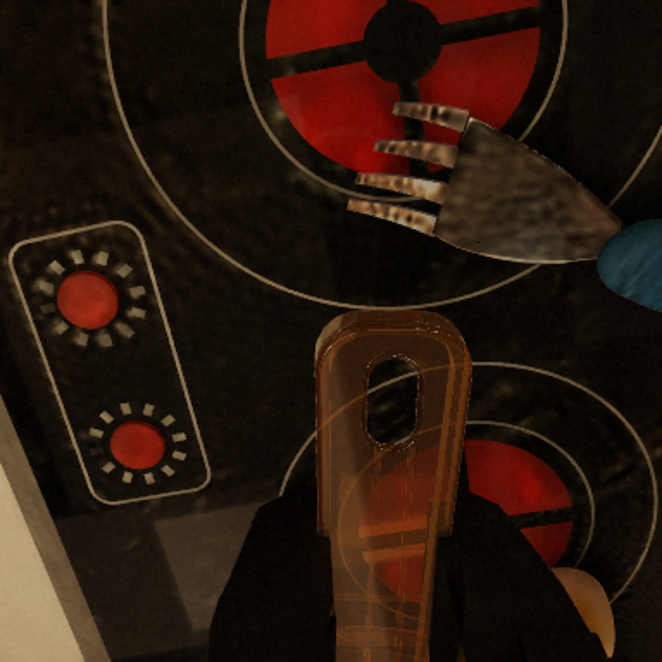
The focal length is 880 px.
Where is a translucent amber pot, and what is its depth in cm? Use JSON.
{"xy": [416, 490], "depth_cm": 13.2}
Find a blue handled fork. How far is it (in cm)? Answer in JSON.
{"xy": [488, 197], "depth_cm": 17.1}
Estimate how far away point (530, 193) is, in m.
0.169
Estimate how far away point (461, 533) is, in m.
0.134
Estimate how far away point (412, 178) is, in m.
0.170
